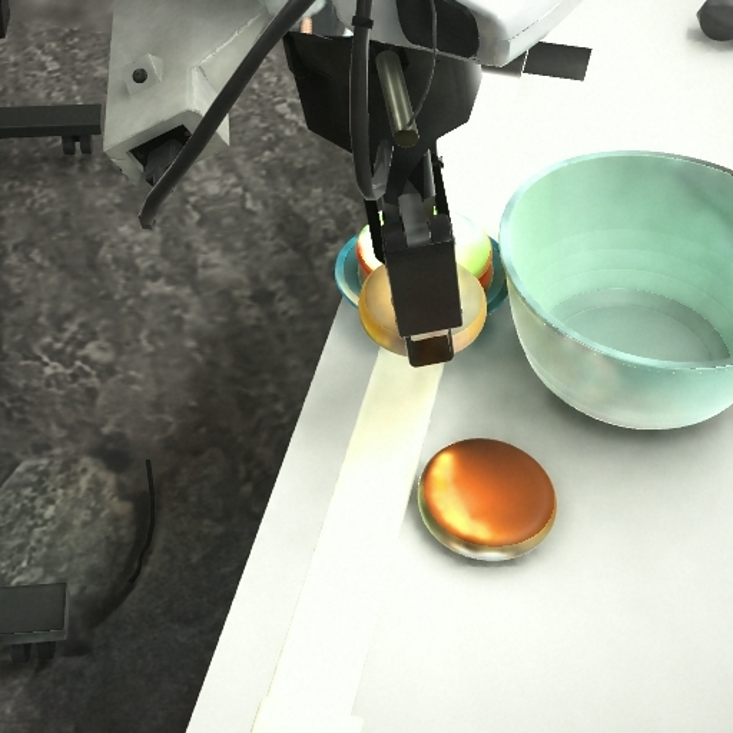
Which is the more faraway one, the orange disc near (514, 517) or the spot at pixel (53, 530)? the spot at pixel (53, 530)
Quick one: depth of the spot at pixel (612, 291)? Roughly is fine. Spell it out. sixty-seven centimetres
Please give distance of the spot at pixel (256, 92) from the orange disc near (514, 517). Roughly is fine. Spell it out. one hundred eighty-two centimetres
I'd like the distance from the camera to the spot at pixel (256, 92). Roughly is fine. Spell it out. two hundred twenty-five centimetres
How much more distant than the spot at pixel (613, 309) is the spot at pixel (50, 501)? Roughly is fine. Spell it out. eighty-eight centimetres
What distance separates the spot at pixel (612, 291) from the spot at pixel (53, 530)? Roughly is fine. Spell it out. one hundred three centimetres
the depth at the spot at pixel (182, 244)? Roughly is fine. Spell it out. one hundred ninety-two centimetres
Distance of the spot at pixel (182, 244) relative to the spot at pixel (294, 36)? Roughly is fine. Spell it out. one hundred fifty-one centimetres
